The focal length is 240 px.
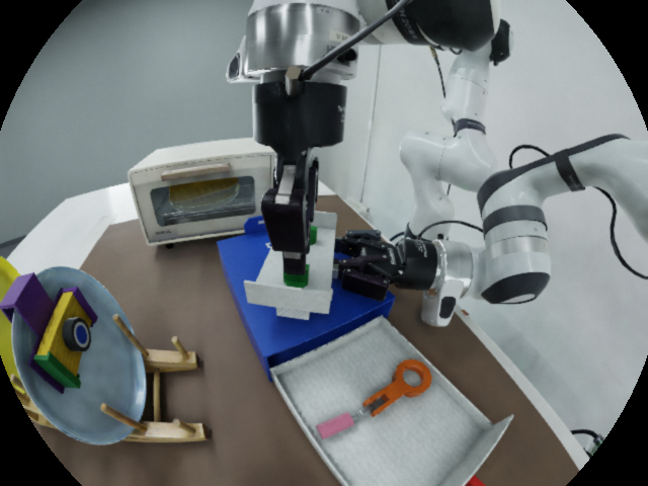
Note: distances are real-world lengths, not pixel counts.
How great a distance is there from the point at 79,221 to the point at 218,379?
89.0 centimetres

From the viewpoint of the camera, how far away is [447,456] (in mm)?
169

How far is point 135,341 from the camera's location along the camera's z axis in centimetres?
20.0

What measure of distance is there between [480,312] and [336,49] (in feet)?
3.688

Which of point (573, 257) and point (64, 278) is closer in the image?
point (64, 278)

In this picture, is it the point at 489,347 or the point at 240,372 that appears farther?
the point at 489,347

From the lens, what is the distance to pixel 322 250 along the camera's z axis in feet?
1.029

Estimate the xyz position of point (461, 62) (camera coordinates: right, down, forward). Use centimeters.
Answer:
(31.3, -41.3, 36.3)

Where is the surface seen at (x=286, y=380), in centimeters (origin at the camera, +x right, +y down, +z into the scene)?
(-4.8, 17.2, 26.0)

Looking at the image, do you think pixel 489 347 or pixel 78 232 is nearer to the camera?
pixel 489 347

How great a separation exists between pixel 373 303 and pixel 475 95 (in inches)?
19.19

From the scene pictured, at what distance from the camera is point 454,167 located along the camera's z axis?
0.427 meters

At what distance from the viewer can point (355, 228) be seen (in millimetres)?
617

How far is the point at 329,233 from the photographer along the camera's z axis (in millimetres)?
352

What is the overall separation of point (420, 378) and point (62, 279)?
450 millimetres

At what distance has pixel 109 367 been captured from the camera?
0.530ft

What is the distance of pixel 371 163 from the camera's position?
155.4 centimetres
